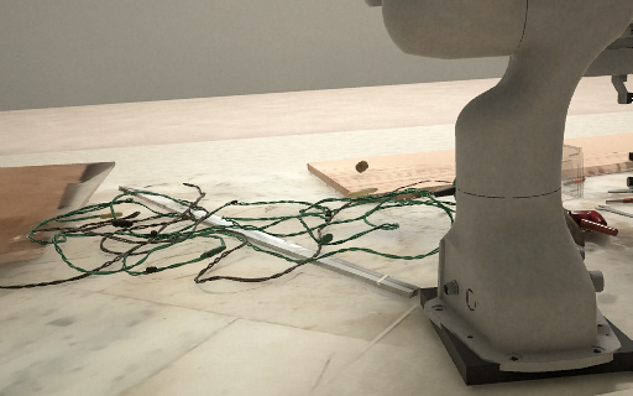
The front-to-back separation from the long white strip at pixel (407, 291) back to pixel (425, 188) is 480 mm.
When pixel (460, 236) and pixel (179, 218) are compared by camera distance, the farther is pixel (179, 218).
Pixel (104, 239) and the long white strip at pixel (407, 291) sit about 539 mm from each other.
